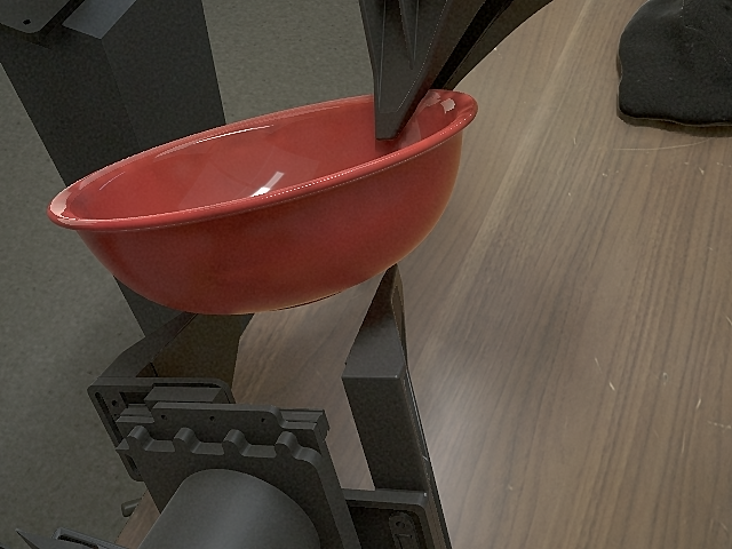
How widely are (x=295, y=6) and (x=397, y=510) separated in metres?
1.820

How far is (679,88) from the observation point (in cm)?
56.0

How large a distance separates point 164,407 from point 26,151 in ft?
5.171

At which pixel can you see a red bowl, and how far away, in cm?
[284, 199], 20.9 cm

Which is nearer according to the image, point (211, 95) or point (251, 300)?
point (251, 300)

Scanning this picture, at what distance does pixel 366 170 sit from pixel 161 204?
14.6 centimetres

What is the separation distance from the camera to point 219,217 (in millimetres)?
215

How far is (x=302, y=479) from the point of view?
24.6 cm

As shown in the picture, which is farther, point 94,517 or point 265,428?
point 94,517

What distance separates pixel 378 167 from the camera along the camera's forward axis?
0.217 metres

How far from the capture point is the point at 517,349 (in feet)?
1.555

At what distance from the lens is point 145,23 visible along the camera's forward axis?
65.6 cm

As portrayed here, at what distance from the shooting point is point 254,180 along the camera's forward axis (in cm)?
35.3

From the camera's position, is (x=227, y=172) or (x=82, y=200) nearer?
(x=82, y=200)

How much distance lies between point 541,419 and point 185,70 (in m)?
0.509

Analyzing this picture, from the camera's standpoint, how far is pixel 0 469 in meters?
1.290

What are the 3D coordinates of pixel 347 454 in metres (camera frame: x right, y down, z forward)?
(-0.011, 0.106, 0.437)

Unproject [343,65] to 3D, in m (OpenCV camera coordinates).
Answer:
(-0.054, -0.507, 1.803)
